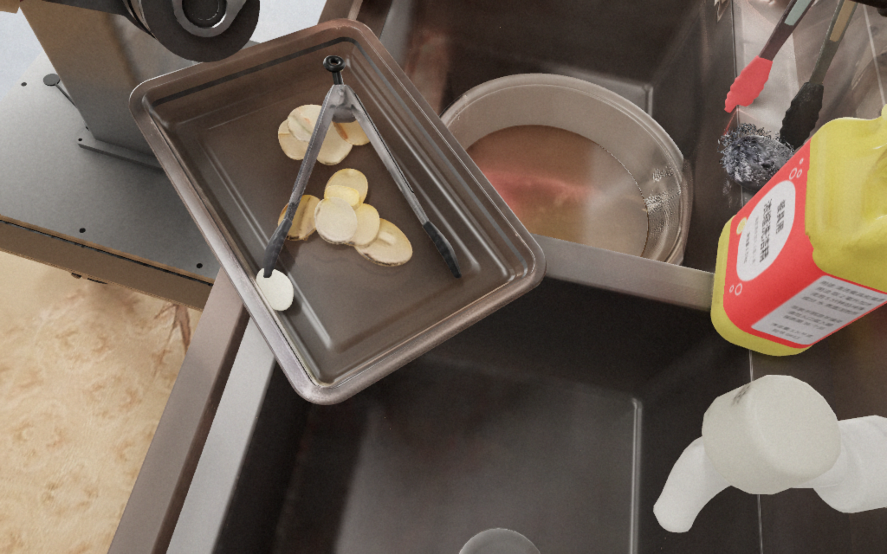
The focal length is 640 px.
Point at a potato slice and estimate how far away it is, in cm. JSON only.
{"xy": [341, 214], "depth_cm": 58.0}
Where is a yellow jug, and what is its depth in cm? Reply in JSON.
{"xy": [799, 254], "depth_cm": 47.3}
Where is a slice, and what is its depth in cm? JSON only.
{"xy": [357, 183], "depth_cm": 60.2}
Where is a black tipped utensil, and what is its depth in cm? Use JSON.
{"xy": [797, 112], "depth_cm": 67.3}
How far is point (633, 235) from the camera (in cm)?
88.1
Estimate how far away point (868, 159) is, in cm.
45.4
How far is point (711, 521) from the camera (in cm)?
59.7
